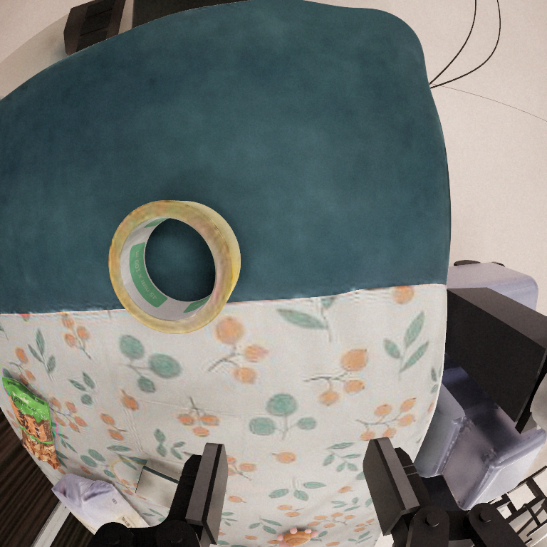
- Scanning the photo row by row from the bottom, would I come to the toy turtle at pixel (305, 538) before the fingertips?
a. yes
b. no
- a.
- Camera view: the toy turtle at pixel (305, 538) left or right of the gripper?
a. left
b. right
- b.
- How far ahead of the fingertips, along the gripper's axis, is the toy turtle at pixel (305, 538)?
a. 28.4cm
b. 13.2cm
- b.
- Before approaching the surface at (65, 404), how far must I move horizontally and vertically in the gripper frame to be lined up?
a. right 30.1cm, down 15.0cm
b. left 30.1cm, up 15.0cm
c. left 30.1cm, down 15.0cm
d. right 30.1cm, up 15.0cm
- c.
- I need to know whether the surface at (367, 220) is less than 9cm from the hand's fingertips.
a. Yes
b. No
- b.
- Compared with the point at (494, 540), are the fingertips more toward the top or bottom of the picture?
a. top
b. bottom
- a.
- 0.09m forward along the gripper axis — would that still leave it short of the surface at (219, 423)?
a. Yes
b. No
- a.
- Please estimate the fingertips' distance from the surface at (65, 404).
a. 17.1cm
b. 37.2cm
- b.
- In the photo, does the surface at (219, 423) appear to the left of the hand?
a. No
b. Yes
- b.
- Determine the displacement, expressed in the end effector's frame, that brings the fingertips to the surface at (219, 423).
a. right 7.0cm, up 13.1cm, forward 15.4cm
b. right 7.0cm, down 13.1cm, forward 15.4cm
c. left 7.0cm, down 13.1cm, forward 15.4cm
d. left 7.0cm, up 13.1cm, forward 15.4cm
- c.
